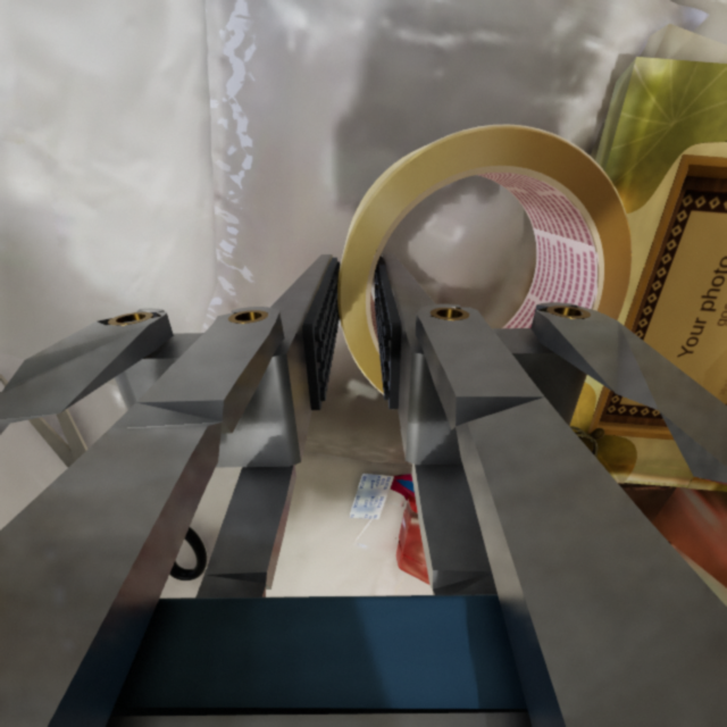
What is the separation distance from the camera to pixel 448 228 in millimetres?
180

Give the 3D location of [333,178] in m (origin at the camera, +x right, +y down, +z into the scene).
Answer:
(-0.015, -0.092, 0.167)

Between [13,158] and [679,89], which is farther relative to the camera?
[13,158]

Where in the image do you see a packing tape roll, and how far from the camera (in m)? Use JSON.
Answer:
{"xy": [596, 277], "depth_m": 0.110}

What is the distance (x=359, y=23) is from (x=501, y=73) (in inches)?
2.69

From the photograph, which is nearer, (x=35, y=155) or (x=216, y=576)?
(x=216, y=576)

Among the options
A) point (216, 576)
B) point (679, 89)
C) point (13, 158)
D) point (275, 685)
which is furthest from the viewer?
point (13, 158)

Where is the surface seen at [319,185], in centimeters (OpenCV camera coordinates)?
(-2.2, -8.9, 16.7)

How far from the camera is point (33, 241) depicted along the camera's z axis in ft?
0.603

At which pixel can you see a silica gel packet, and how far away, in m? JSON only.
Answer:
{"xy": [367, 492], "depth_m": 0.264}

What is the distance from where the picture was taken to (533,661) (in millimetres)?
15

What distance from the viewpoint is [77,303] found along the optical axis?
7.79 inches

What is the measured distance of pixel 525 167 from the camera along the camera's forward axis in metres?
0.094

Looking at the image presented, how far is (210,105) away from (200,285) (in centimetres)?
9.1

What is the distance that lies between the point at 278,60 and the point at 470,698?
0.676 ft

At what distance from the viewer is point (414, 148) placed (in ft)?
0.540

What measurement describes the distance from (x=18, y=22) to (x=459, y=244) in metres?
0.229

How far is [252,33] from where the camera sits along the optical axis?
0.148 meters

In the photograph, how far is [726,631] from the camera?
1.5 centimetres
